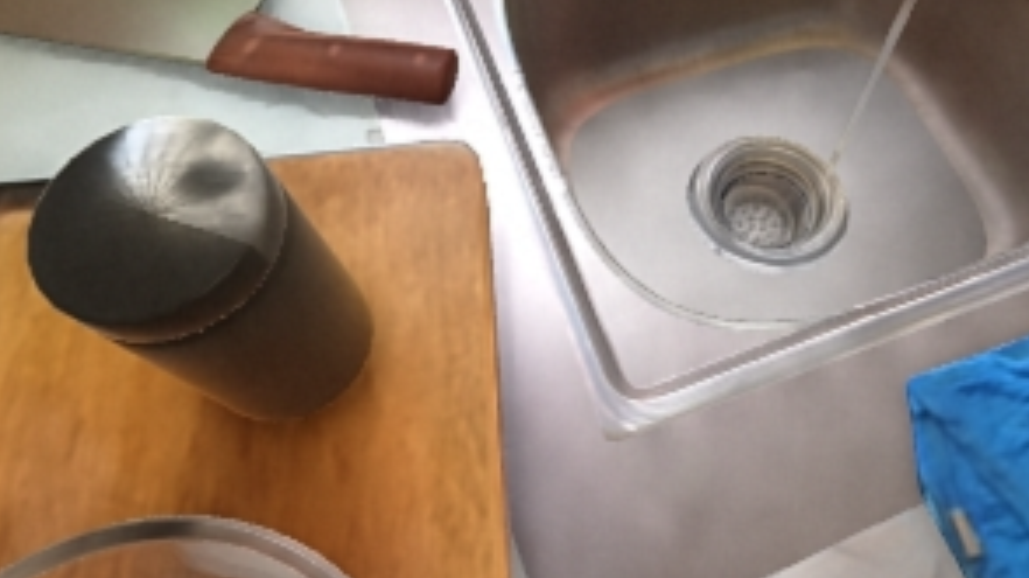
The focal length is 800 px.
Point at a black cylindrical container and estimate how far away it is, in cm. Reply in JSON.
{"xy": [106, 232], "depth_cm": 19.8}
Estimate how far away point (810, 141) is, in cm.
59.9
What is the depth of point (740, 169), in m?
0.60
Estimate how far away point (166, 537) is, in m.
0.20
